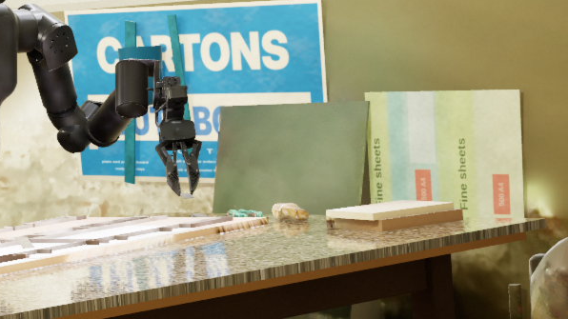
Q1. Quick one: the spot at pixel (447, 279) nearer the lens than the spot at pixel (156, 97)?
Options: Yes | No
A1. Yes

Q2. Which lies at the greater depth: the spot at pixel (336, 154) or the board at (53, 246)?
Options: the board at (53, 246) | the spot at pixel (336, 154)
A2. the spot at pixel (336, 154)

Q3. I want to know how far the brown lumpy block at (295, 211) is from the camera.
Options: 0.5m | 2.1m | 1.0m | 4.6m
A3. 4.6m

Q4. depth from camera for the spot at pixel (192, 270)
Options: 2.0m | 3.8m
A4. 3.8m

